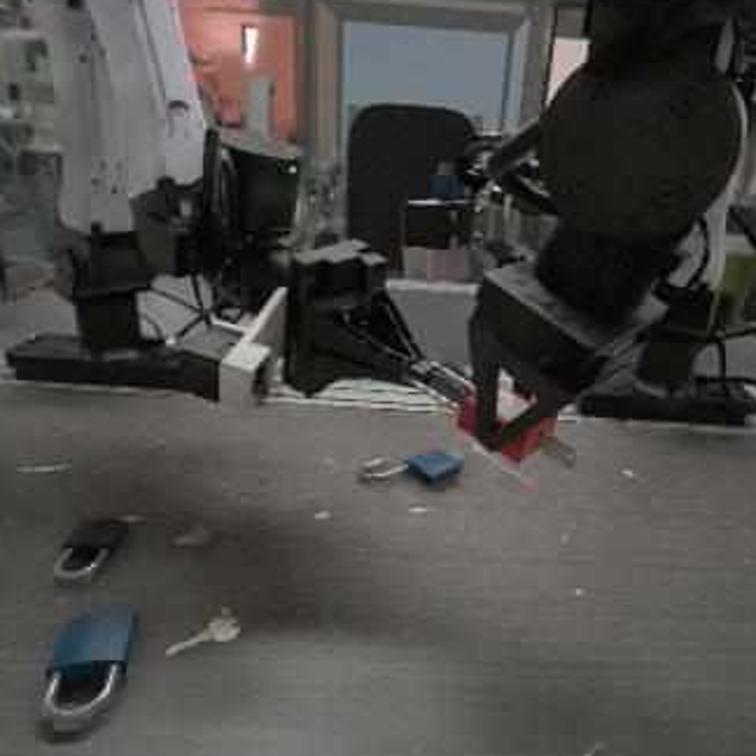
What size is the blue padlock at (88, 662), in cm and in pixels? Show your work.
Physical size ≈ 6.1 cm
Edge pixels: (65, 723), (109, 611)
Size in the image = sqrt((109 - 65)^2 + (723 - 611)^2) = 120 px
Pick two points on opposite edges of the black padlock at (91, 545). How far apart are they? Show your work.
Physical size ≈ 5.2 cm
Edge pixels: (65, 578), (113, 518)
Size in the image = sqrt((113 - 65)^2 + (578 - 518)^2) = 77 px
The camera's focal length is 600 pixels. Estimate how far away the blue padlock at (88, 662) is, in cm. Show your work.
Depth = focal length * physical size / size in the image = 600 * 6.1 / 120 = 30.5 cm
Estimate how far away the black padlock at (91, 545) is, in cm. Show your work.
Depth = focal length * physical size / size in the image = 600 * 5.2 / 77 = 40.5 cm
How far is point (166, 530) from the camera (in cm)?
42.7
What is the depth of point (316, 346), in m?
0.40
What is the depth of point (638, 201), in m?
0.18
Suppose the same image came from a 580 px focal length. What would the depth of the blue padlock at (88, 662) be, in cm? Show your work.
Depth = focal length * physical size / size in the image = 580 * 6.1 / 120 = 29.5 cm
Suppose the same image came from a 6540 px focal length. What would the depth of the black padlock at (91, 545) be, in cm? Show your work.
Depth = focal length * physical size / size in the image = 6540 * 5.2 / 77 = 441.7 cm
